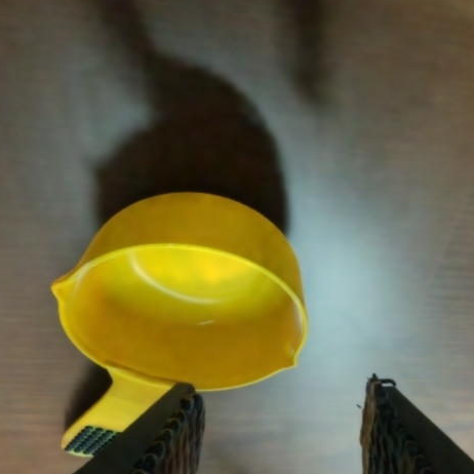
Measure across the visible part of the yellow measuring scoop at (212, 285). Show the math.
Actual size ≈ 6.7 cm
Edges: (76, 346), (293, 249)
Size in the image = √((293 − 76)² + (346 − 249)²) = 238 px
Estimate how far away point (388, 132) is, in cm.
12.6
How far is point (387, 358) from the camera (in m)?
0.186
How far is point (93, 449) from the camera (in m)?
0.180
